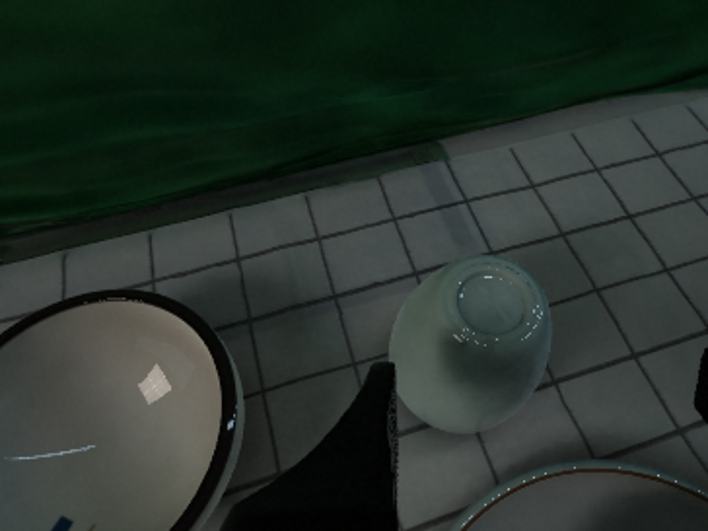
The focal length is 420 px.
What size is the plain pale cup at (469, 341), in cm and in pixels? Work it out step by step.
Actual span ~ 6.2 cm
Edge pixels: (416, 288), (526, 398)
Span in the image = sqrt((526 - 416)**2 + (398 - 288)**2) = 156 px
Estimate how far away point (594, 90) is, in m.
0.30
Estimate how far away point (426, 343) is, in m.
0.15
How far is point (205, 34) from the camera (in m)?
0.18
